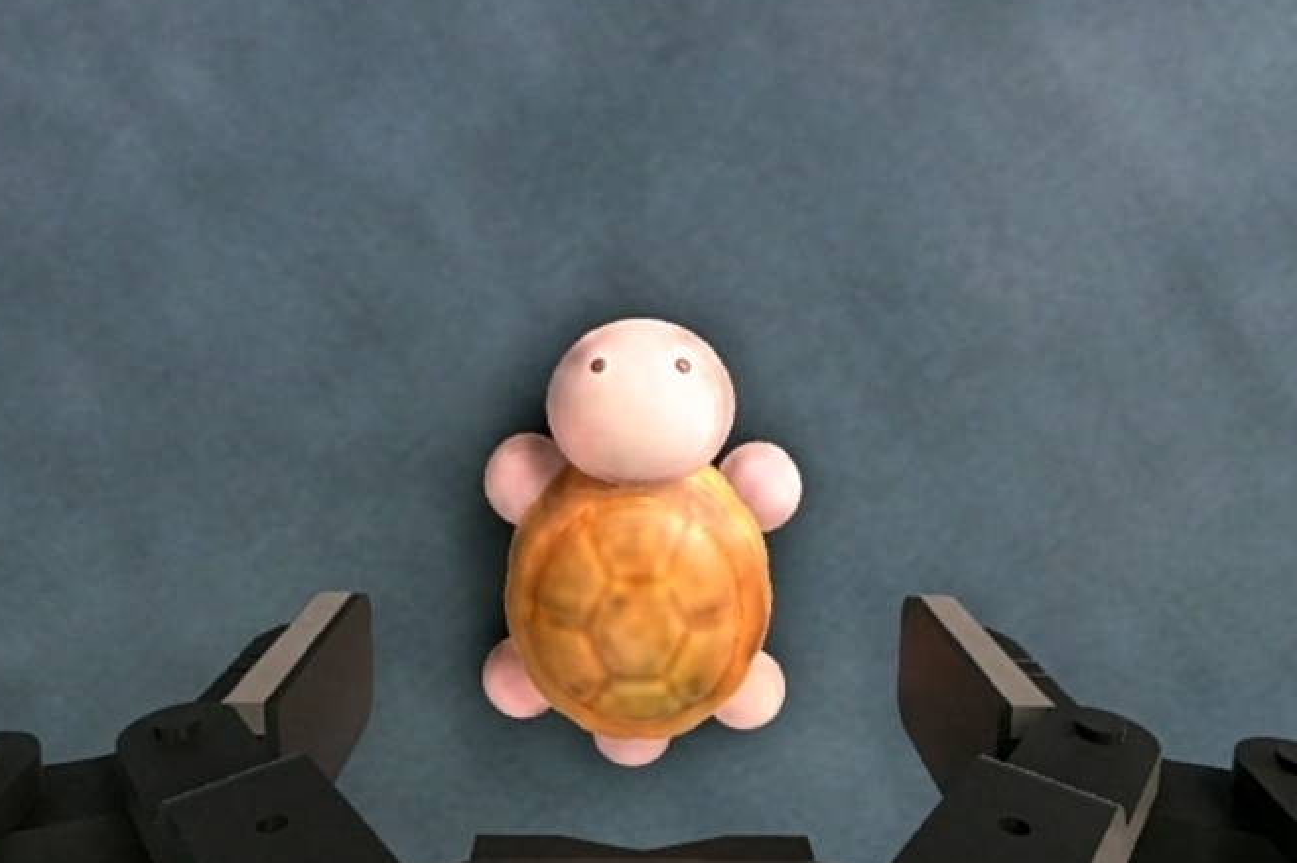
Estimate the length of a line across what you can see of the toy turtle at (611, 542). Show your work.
Real span ≈ 4.4 cm
Endpoints: (512, 541), (764, 544)
Apparent span = √((764 - 512)² + (544 - 541)²) = 252 px
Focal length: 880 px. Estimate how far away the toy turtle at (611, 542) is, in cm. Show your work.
Depth = focal length × real span / apparent span = 880 × 4.4 / 252 = 15.4 cm
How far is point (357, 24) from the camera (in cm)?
15.9
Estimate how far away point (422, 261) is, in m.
0.165
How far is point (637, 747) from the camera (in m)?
0.169
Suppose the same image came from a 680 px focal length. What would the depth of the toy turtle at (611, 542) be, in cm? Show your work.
Depth = focal length × real span / apparent span = 680 × 4.4 / 252 = 11.9 cm
